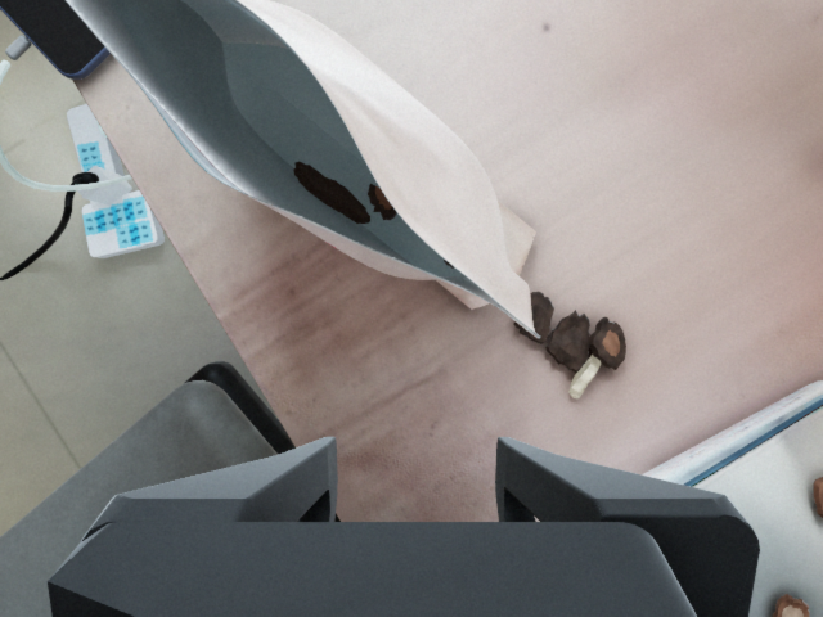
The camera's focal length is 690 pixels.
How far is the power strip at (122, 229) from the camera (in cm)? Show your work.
Physical size ~ 6.3 cm
Endpoints: (117, 207), (128, 251)
Size in the image = sqrt((128 - 117)**2 + (251 - 207)**2) = 45 px
Distance = focal length * physical size / size in the image = 690 * 6.3 / 45 = 96.6 cm
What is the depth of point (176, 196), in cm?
39.0
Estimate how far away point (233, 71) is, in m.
0.344
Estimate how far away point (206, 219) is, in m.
0.390
